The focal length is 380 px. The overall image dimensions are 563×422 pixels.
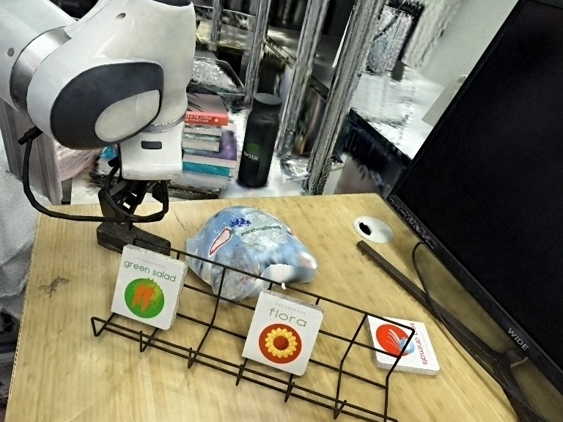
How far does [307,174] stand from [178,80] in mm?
637

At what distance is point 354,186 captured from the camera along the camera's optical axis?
4.860 ft

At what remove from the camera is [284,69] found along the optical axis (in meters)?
1.821

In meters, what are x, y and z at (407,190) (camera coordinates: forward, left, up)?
(0.796, -0.261, 0.043)

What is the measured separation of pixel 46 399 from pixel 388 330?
0.477 meters

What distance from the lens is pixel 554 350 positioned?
53.4 centimetres

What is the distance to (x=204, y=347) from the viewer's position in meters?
0.541

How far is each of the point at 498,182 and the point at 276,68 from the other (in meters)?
1.475

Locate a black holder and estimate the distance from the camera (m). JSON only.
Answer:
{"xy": [149, 343], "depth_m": 0.522}

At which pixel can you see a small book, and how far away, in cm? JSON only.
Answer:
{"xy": [284, 321], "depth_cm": 51.4}

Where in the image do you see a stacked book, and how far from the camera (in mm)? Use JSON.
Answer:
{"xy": [194, 127], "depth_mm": 906}

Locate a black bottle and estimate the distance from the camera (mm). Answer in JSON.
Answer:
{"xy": [251, 174], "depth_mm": 966}

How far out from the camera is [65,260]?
24.11 inches

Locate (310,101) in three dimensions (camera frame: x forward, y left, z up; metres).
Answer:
(1.599, -0.121, 0.457)

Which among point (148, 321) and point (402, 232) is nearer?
point (148, 321)

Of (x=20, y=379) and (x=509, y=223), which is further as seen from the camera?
(x=509, y=223)

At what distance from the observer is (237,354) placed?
0.542m

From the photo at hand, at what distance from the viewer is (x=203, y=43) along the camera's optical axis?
1895 mm

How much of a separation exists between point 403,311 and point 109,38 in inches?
23.73

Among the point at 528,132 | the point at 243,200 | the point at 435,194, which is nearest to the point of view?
the point at 528,132

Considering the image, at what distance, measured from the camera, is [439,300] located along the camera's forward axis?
0.721m
